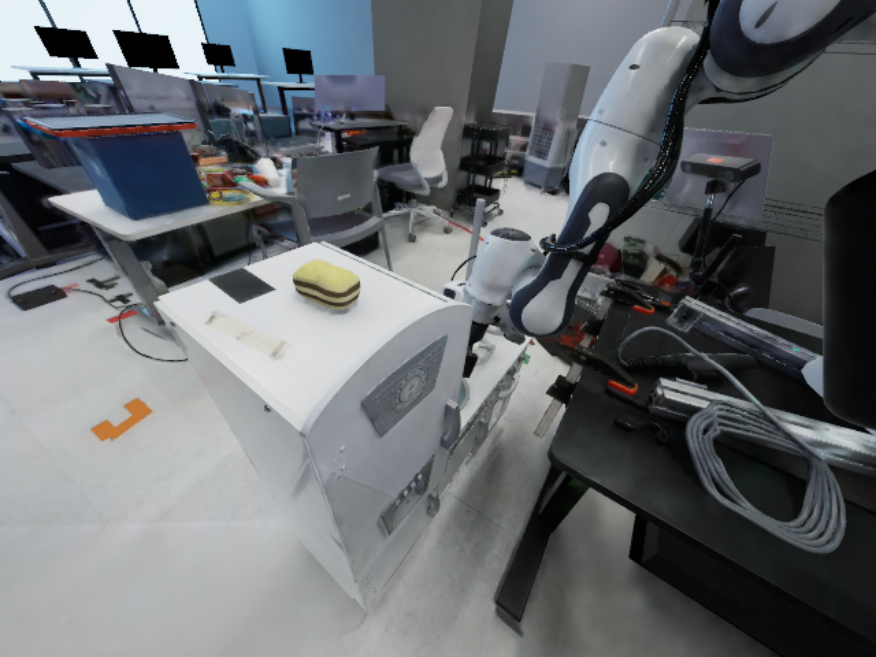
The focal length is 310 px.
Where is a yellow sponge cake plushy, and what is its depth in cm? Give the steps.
Location: (334, 285)
Opposite edges: (294, 271), (358, 296)
Apparent size = sqrt((358 - 294)**2 + (296 - 271)**2) = 69 px
True size ~ 8.5 cm
Depth = focal length * true size / apparent size = 310 * 8.5 / 69 = 38.2 cm
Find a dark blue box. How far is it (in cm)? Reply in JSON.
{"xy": [138, 121], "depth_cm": 115.6}
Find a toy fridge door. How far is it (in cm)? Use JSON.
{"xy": [370, 496], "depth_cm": 42.3}
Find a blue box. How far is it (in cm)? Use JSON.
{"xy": [134, 178], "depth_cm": 111.5}
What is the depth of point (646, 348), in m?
0.569
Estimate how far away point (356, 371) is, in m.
0.273
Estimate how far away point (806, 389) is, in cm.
51.7
